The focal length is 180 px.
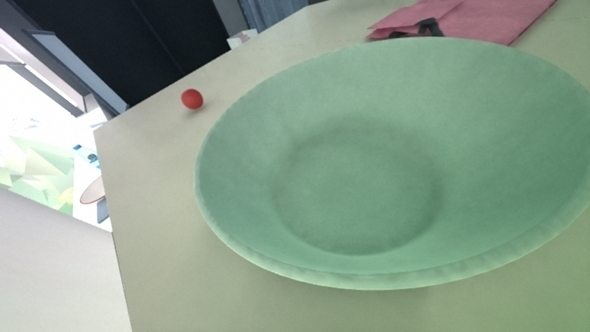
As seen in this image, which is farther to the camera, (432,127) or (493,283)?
(432,127)

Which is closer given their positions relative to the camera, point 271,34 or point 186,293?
point 186,293

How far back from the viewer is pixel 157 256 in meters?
0.130

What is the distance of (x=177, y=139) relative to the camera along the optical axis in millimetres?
251

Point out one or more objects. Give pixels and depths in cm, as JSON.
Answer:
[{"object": "small red fruit", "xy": [192, 101], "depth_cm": 28.8}, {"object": "green bowl", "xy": [391, 134], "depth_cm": 12.5}]

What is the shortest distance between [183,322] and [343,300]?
0.085 metres

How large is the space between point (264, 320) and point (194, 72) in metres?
0.601

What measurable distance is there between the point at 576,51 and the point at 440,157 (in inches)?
6.72

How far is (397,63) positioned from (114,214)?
10.66 inches

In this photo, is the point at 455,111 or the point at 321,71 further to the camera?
the point at 321,71

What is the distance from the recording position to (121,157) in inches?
10.54

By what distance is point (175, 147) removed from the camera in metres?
0.236

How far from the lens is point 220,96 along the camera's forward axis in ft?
1.039

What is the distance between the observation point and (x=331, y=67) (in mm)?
127

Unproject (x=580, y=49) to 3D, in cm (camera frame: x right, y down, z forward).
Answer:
(22.1, -9.0, 14.2)

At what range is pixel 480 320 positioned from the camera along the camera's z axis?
68mm

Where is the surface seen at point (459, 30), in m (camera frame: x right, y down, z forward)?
(0.176, -0.146, 0.197)

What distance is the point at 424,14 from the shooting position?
0.236 meters
